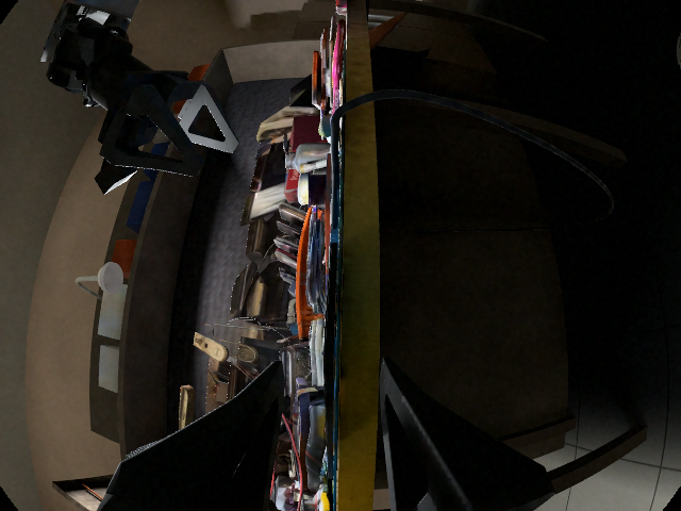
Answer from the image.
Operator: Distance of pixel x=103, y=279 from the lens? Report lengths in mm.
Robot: 362 millimeters
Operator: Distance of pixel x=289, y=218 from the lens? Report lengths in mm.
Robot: 597 millimeters
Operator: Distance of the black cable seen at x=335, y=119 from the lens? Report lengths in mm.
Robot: 159 millimeters
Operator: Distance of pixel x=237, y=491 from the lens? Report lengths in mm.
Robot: 67 millimeters
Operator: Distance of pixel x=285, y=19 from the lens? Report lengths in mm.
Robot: 1213 millimeters
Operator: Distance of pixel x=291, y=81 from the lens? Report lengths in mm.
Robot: 909 millimeters
